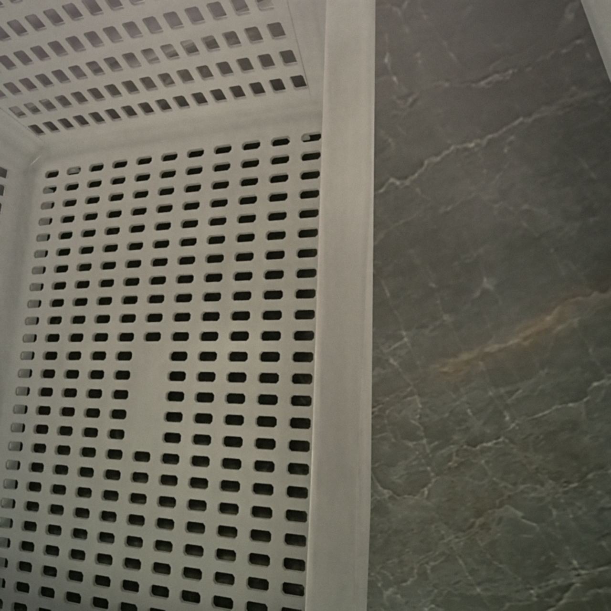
Q1. what's the gap in depth from the point at (354, 292) to the point at (124, 524)
(Unit: inches)
A1. roughly 4.9 inches

Q2. what's the gap in depth from the point at (324, 257) to the point at (412, 486)
(Unit: inches)
A2. roughly 3.4 inches

Q3. what's the gap in depth from the white plastic basket at (342, 185) to the point at (591, 452)
(Unit: inches)
A3. roughly 2.5 inches

Q4. please estimate depth for the point at (352, 563)
(Unit: inches)
A4. roughly 5.0 inches

Q5. What's the depth to the point at (360, 287)? (Unit: inches)
A5. roughly 5.4 inches

